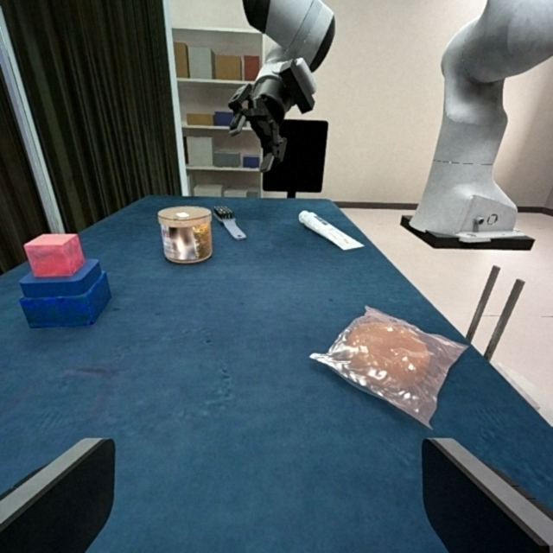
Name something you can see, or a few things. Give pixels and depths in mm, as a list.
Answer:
- grey brush (223,218): 706 mm
- pink cube (49,259): 306 mm
- bagged baked good (363,360): 255 mm
- white toothpaste tube (322,226): 639 mm
- blue block (54,301): 311 mm
- jar (196,242): 476 mm

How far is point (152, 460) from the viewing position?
198mm

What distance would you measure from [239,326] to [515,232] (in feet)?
2.100

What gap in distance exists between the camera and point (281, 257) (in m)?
0.524

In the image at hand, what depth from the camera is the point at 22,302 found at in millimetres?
306

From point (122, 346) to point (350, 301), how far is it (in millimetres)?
273

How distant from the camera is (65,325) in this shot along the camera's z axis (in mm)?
324

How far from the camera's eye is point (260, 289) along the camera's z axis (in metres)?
0.418

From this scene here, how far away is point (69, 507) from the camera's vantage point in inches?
2.54

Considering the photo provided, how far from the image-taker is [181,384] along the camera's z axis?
25.8 centimetres

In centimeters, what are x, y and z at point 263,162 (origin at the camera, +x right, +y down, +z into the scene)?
(-2.5, -23.0, 59.9)

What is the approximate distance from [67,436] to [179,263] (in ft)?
1.014

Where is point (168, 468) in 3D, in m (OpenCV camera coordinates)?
(-0.070, 0.125, 0.193)

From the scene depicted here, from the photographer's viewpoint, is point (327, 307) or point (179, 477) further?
point (327, 307)

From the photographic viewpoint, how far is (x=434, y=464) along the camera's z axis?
76 millimetres

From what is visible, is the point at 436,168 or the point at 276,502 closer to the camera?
the point at 276,502

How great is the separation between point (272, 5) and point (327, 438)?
0.670m

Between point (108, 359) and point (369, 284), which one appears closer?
point (108, 359)
